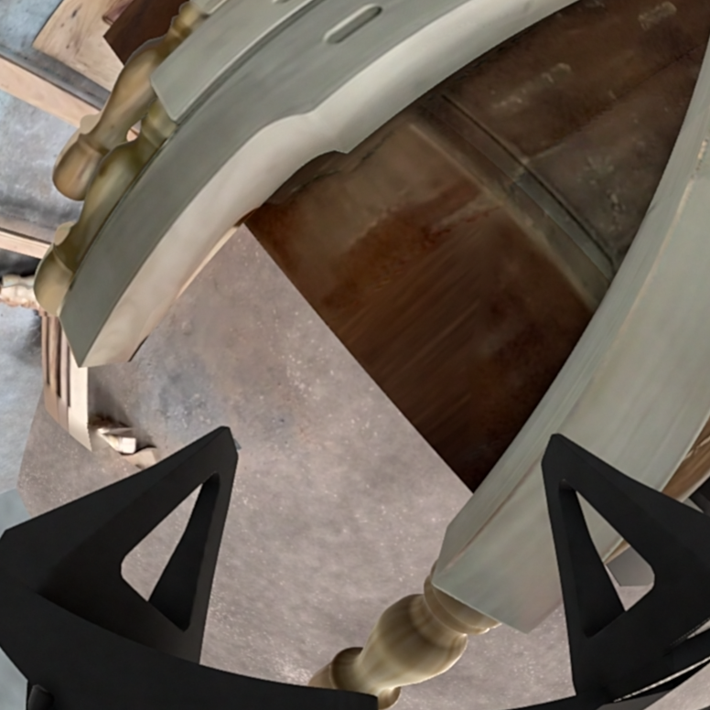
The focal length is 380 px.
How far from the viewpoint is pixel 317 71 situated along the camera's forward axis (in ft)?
0.533

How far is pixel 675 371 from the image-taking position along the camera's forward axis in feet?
0.407

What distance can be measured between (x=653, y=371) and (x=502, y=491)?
0.300 ft

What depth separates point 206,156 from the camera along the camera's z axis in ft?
0.610

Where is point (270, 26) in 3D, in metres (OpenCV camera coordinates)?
(-0.059, -0.204, 0.169)

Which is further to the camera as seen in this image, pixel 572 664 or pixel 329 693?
pixel 572 664

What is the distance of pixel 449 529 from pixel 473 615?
2.39 inches

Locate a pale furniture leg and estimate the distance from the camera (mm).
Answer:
(499, 575), 155 mm

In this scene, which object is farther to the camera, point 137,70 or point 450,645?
point 137,70

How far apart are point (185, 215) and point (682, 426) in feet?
0.929

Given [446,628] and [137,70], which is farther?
[137,70]

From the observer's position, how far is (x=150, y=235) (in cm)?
20.1

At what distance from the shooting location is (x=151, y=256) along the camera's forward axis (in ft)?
0.674

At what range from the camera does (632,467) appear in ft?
0.434

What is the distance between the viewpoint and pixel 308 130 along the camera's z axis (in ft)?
0.640

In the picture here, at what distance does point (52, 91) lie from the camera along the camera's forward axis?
51.6 cm

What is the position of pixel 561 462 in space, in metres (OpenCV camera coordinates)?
(0.059, 0.032, 0.094)

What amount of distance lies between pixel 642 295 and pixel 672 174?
100 mm
